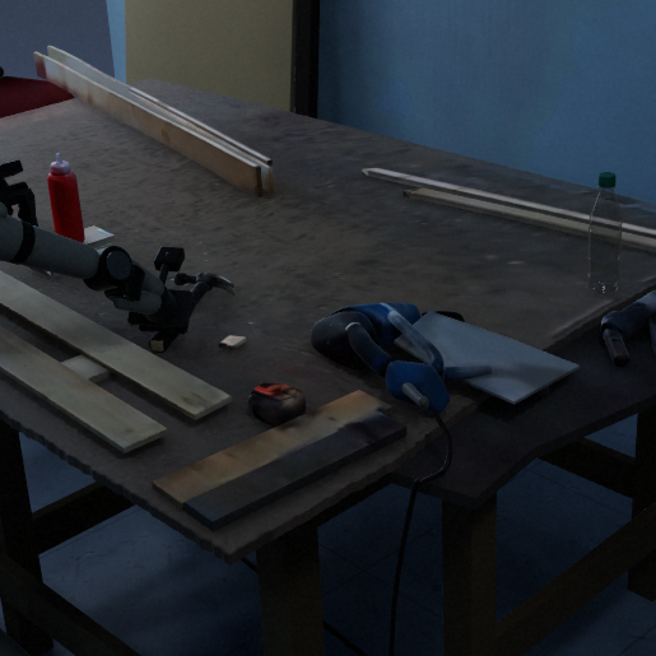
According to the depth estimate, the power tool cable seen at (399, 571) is 6.1 ft from the camera.
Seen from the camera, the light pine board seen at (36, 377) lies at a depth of 6.8 ft.
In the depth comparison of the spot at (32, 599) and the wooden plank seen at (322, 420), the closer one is the wooden plank seen at (322, 420).
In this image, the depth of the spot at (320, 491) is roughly 5.8 ft.
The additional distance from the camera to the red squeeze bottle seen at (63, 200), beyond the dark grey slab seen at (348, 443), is 2.1 ft.
